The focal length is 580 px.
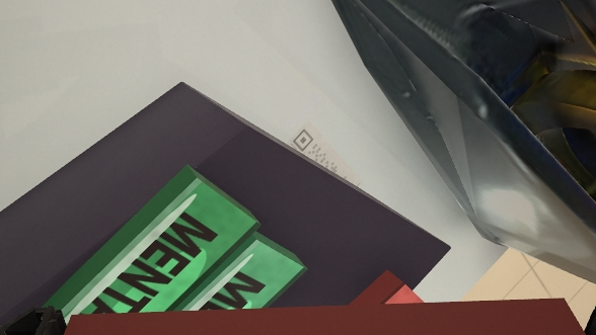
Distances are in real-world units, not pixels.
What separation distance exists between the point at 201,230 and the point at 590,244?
15.9 cm

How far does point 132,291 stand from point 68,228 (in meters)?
0.032

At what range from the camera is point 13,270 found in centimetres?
16.6

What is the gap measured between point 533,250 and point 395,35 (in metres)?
0.165

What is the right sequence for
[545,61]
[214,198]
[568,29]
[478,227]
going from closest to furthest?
[214,198] → [568,29] → [545,61] → [478,227]

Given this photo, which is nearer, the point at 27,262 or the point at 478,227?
the point at 27,262

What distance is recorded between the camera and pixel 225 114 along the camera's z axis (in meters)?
0.178

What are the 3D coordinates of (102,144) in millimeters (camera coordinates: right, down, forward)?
(-70, -8, 207)

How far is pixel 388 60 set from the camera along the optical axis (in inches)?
7.89

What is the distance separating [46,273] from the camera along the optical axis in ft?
0.512

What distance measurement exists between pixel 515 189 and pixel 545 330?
0.122 metres

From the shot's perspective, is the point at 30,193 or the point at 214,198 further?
the point at 30,193

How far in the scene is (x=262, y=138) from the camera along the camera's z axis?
0.168 m

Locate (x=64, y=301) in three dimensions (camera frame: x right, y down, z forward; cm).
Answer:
(-6.0, 3.4, 14.8)

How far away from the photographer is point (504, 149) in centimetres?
18.2

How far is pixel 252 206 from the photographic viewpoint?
0.571 feet

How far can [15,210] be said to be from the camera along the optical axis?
19.9 centimetres

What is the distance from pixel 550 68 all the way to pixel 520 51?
20 mm

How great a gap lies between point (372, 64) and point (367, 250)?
0.212 ft

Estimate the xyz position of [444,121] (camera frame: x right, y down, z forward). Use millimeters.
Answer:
(52, -16, 204)

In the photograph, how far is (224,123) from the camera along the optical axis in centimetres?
17.3

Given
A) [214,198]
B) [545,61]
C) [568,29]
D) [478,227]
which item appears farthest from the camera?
[478,227]
